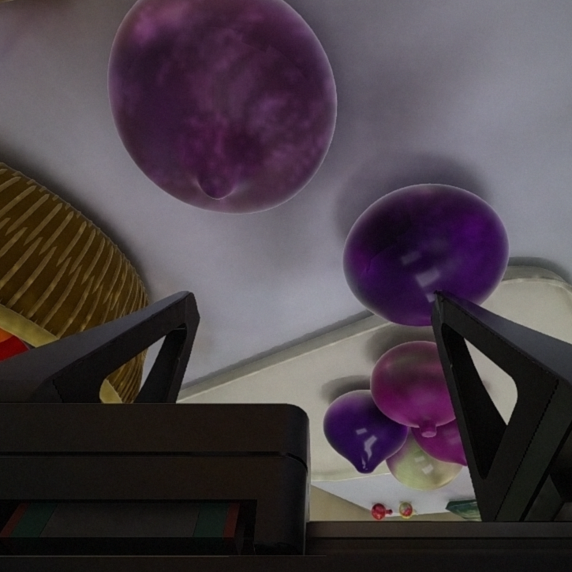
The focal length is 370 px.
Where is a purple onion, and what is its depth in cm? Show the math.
Pixel: (416, 225)
Edges: (347, 285), (502, 220)
Size in the image = sqrt((502 - 347)^2 + (285 - 220)^2) = 168 px
Real size ≈ 7.6 cm
Distance = focal length * real size / size in the image = 370 * 7.6 / 168 = 16.7 cm
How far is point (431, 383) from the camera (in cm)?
24.8
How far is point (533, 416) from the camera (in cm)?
7.7
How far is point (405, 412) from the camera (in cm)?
25.9
